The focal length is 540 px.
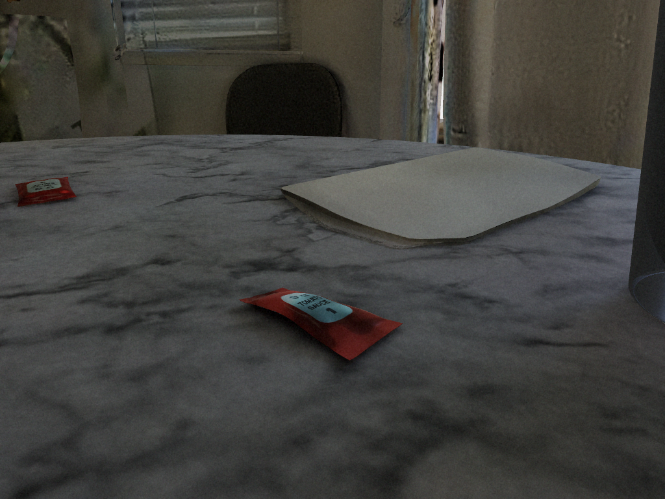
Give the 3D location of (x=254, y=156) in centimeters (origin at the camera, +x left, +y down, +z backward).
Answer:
(7.6, -9.2, -53.6)

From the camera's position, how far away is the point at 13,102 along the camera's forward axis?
5.154ft

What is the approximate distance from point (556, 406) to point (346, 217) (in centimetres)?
19.8

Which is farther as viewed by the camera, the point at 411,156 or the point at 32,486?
the point at 411,156

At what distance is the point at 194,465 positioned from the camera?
14.0 cm

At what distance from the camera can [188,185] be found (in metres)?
0.424

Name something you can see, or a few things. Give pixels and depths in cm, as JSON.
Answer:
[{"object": "red sachet", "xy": [352, 329], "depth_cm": 19.8}, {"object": "white paper", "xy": [385, 201], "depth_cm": 35.5}]

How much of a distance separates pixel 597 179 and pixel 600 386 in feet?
0.890

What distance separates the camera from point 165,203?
377mm

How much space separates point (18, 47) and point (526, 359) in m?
1.772

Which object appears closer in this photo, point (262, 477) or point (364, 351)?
point (262, 477)

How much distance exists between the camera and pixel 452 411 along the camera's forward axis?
160 millimetres

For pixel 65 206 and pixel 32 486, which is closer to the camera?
pixel 32 486

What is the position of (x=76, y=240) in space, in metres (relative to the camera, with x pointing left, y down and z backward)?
(0.144, -0.005, -0.305)

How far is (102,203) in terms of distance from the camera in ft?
1.240

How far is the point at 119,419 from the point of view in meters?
0.158

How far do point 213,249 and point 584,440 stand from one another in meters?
0.200

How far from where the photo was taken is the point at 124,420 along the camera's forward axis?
0.157 meters
